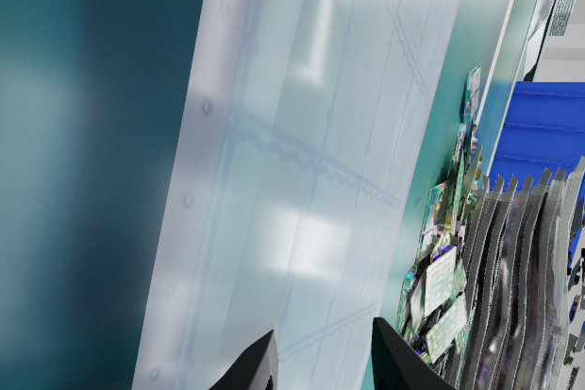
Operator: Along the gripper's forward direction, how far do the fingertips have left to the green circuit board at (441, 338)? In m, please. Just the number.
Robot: 0.184
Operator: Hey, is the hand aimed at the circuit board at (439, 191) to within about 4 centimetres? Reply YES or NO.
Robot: NO.
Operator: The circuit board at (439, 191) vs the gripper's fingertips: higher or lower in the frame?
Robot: Higher.
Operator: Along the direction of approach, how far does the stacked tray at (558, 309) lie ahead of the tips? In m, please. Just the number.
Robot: 0.245
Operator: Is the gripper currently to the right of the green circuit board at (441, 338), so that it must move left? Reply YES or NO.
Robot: NO.
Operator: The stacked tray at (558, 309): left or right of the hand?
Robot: right
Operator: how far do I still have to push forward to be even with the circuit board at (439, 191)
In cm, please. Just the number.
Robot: 19.3
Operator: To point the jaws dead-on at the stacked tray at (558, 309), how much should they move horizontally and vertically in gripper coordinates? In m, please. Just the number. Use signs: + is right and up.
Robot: 0.275, -0.197
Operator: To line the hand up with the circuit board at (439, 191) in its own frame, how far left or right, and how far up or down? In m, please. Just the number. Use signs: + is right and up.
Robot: 0.094, -0.031
